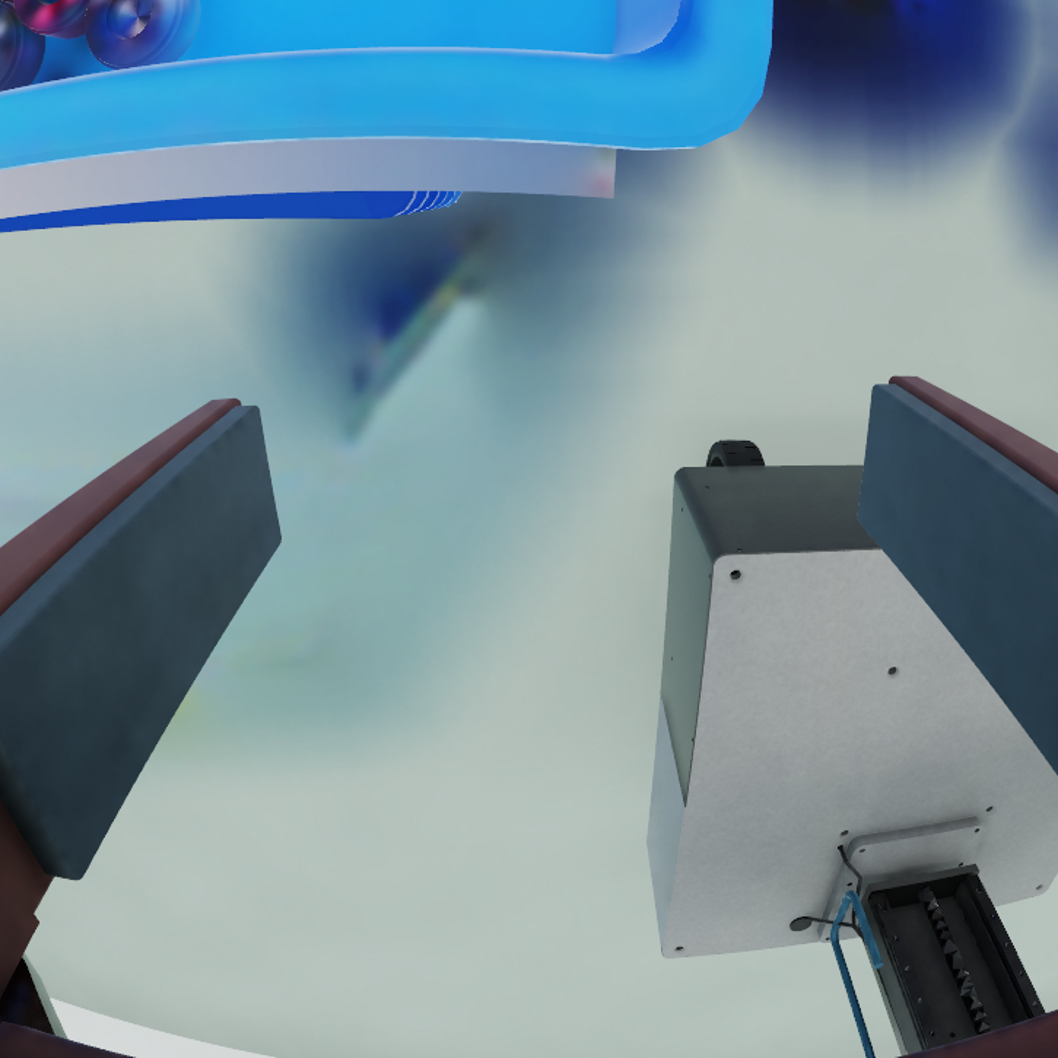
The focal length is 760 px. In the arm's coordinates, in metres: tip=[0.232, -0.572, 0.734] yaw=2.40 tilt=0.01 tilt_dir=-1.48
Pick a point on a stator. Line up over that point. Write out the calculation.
Stator: at (158, 26)
Spot straight below the gripper: (543, 218)
Error right in the image: about -0.110 m
Error up in the image: about 0.095 m
Image right, in the arm's axes = (cos(yaw), sin(yaw)) = (cos(2.40), sin(2.40)) = (-0.737, 0.675)
Image up, in the arm's axes = (-sin(yaw), cos(yaw)) = (-0.675, -0.737)
Move = error right * image right + error up * image up = -0.110 * (-0.737, 0.675) + 0.095 * (-0.675, -0.737) = (0.017, -0.144) m
Target = tip + move = (0.232, -0.572) + (0.017, -0.144) = (0.249, -0.716) m
Length of the move = sqrt(0.017^2 + (-0.144)^2) = 0.145 m
Lined up before the move (within 0.02 m)? 0.145 >= 0.02, so no
